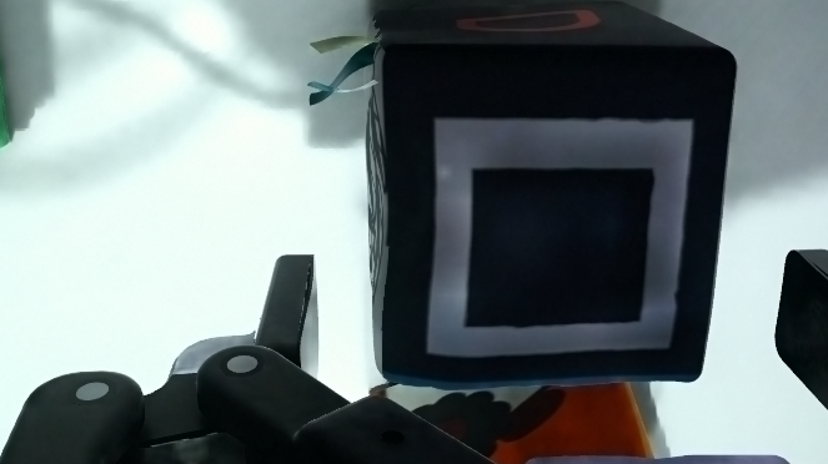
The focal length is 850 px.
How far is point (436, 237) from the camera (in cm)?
18.4
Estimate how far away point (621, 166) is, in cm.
17.9
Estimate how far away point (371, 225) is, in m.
0.219
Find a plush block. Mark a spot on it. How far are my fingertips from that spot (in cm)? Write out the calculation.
Where the fingertips would meet: pixel (535, 265), depth ≈ 17.1 cm
Plush block: pixel (573, 175), depth ≈ 17.9 cm
Ahead = object depth − fingertip depth = 17.9 − 17.1 = 0.8 cm
Right of the fingertips ≈ 1.0 cm
Down from the fingertips ≈ -1.8 cm
Straight-line distance = √(ahead² + right² + down²) = √(0.8² + 1.0² + (-1.8)²) = 2.2 cm
